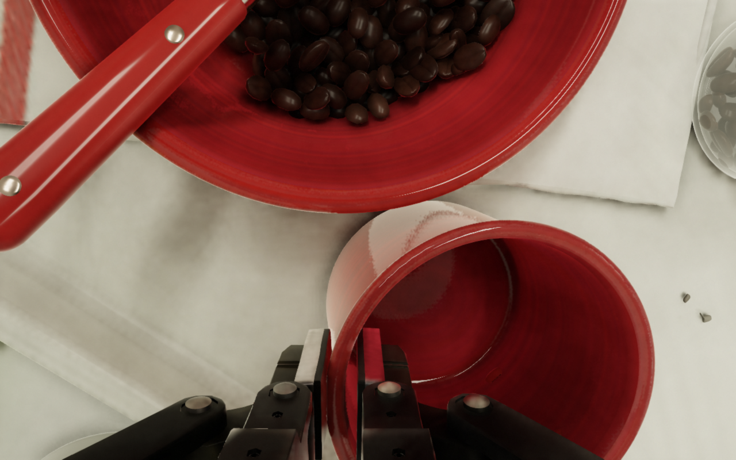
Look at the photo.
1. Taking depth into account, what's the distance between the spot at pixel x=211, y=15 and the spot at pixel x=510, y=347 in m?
A string stretched from the spot at pixel x=211, y=15 to the spot at pixel x=510, y=347 would measure 0.164 m.
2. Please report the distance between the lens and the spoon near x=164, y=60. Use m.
Measured from the camera, the spoon near x=164, y=60 is 0.136 m away.
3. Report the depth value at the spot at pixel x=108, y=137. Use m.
The spot at pixel x=108, y=137 is at a depth of 0.133 m.
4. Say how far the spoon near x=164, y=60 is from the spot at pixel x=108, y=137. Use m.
In the real scene, the spoon near x=164, y=60 and the spot at pixel x=108, y=137 are separated by 0.023 m, point to point.
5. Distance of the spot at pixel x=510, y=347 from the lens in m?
The depth of the spot at pixel x=510, y=347 is 0.229 m.
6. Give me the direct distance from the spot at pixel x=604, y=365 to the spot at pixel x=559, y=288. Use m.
Between the spot at pixel x=604, y=365 and the spot at pixel x=559, y=288, the distance is 0.030 m.
